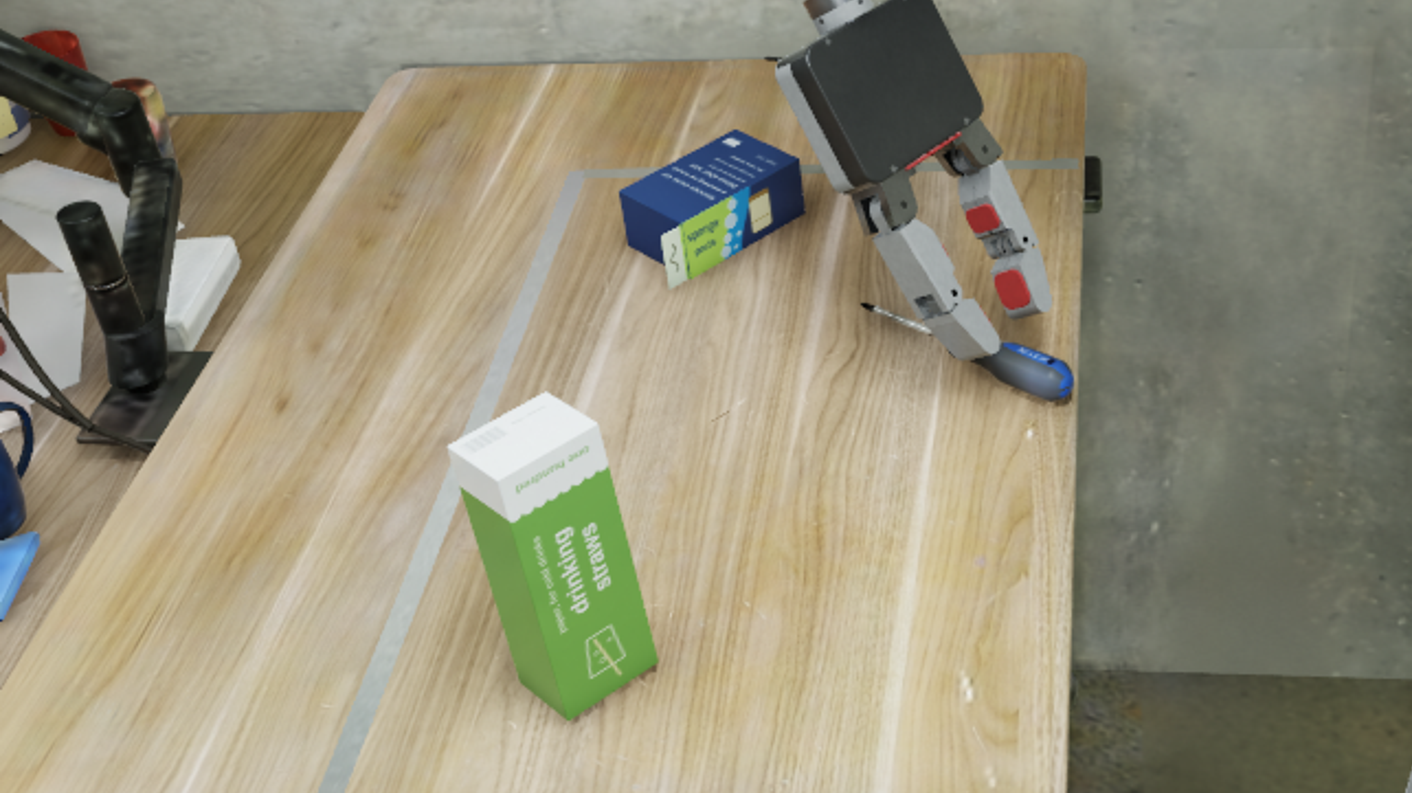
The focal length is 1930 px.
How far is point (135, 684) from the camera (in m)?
1.335
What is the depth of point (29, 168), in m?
2.072
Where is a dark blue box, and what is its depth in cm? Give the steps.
Position in the image: (688, 233)
Opposite edges: (630, 247), (798, 158)
Size in the image = √((798 − 630)² + (247 − 158)²) = 190 px
True size ≈ 17.1 cm
Distance from the camera = focal length × true size / size in the image = 1930 × 17.1 / 190 = 173.7 cm
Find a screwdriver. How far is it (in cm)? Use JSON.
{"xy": [1044, 385], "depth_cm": 149.2}
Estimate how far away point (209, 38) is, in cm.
209.9
